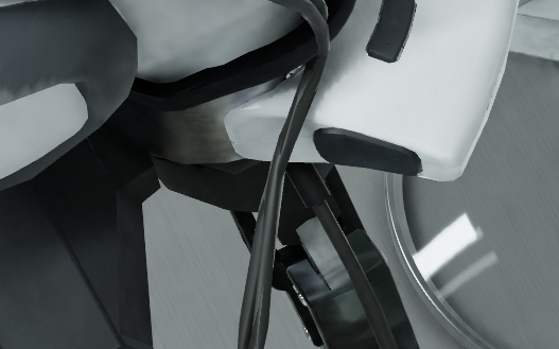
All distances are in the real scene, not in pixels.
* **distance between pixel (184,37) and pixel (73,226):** 93 millimetres
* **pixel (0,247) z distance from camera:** 1064 millimetres
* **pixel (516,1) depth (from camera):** 1056 millimetres
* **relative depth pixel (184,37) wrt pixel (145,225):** -796 millimetres
